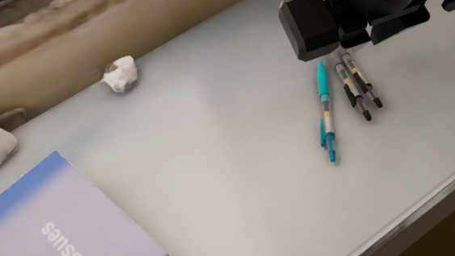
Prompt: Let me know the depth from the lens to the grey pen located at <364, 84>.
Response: 53.4 cm.

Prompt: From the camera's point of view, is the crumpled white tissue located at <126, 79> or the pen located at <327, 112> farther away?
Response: The crumpled white tissue.

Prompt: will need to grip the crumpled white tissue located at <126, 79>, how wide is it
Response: 4.4 cm.

